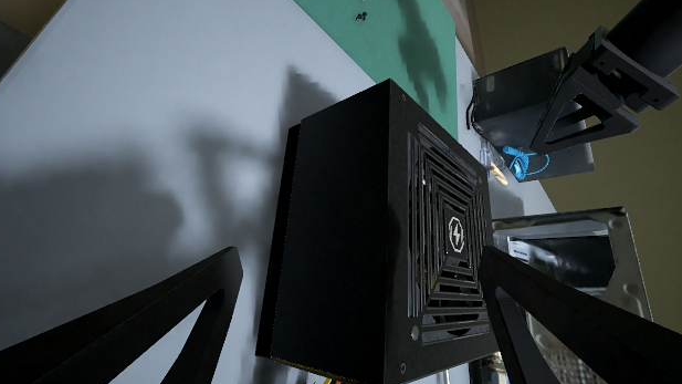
1. How far off is point (485, 199) from whoever took this picture (metres)? No need to be exact. Digits only.
0.24
2. Find the depth of point (338, 308). Answer in metres. No need to be exact. Digits only.
0.14
3. Please tell me the depth of point (448, 339) as seen from the camera. Answer in metres. No need to be exact. Digits only.
0.16
